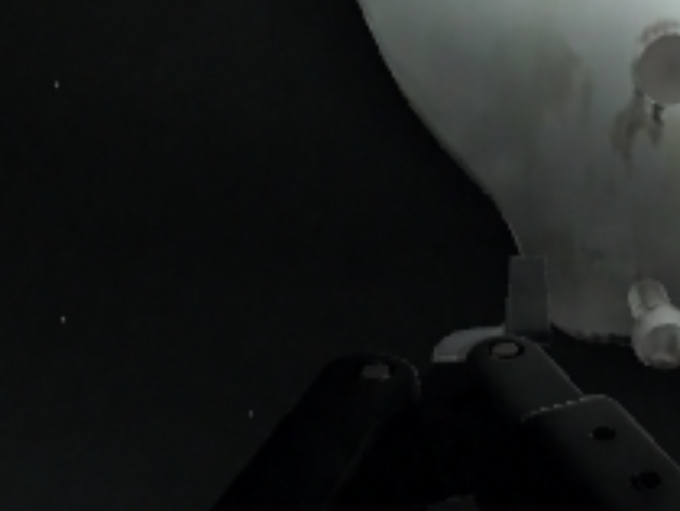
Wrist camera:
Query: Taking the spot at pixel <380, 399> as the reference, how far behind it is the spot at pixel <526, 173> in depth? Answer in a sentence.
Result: The spot at pixel <526, 173> is more remote from the camera than the spot at pixel <380, 399> by 5 cm.
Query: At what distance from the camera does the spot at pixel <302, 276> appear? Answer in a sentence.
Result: The camera sees the spot at pixel <302, 276> at a depth of 20 cm.
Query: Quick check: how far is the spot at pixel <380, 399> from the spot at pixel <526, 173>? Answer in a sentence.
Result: Taking depth into account, the spot at pixel <380, 399> and the spot at pixel <526, 173> are 7 cm apart.
